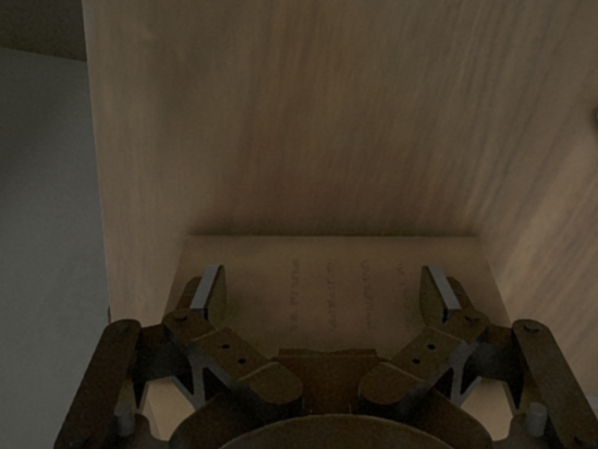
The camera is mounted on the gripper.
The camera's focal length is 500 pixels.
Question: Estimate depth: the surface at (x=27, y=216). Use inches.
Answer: I'd estimate 28.4 in.

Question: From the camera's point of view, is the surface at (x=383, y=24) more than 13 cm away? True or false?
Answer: true

